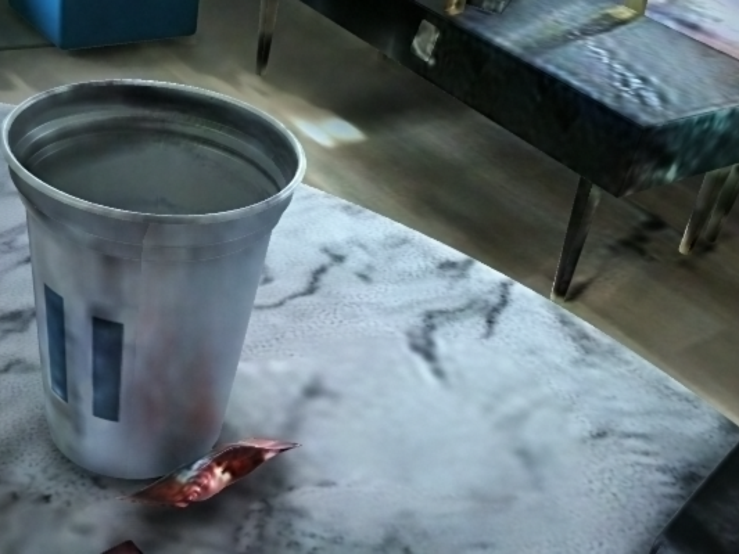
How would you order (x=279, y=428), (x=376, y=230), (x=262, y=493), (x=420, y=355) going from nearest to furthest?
(x=262, y=493) → (x=279, y=428) → (x=420, y=355) → (x=376, y=230)

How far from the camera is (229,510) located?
35.5cm

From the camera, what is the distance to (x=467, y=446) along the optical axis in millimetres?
408

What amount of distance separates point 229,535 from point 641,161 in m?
1.44

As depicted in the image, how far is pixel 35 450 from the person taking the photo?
36.1 cm

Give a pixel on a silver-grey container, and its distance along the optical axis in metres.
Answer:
(133, 251), 0.290 metres

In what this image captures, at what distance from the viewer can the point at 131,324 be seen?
0.31 m

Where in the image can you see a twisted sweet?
(214, 464)

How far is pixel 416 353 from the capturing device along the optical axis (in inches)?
17.86

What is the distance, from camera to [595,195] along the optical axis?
1.77m

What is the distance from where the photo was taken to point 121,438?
0.34m

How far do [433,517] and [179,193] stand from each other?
0.516ft

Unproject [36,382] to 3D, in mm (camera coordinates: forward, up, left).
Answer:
(391, -43, 134)

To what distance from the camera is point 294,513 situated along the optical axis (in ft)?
1.18

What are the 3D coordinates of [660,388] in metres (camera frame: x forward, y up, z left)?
(0.467, -0.053, -0.138)

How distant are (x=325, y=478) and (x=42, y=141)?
0.535ft

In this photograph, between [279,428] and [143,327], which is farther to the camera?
[279,428]

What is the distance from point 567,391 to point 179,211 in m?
0.20

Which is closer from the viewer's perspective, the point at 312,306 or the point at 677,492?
the point at 677,492
